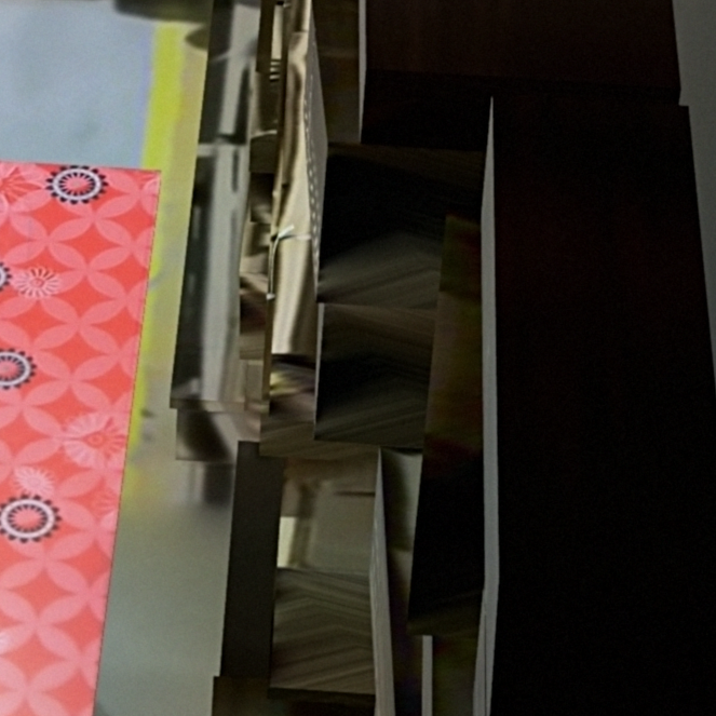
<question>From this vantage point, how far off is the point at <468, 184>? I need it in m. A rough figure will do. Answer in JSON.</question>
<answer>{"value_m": 3.1}</answer>
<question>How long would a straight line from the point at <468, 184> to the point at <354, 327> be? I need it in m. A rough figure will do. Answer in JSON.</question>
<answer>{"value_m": 0.2}</answer>
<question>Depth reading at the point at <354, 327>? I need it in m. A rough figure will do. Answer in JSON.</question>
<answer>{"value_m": 3.2}</answer>
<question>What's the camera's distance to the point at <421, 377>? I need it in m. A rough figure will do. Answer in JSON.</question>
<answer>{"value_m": 3.2}</answer>
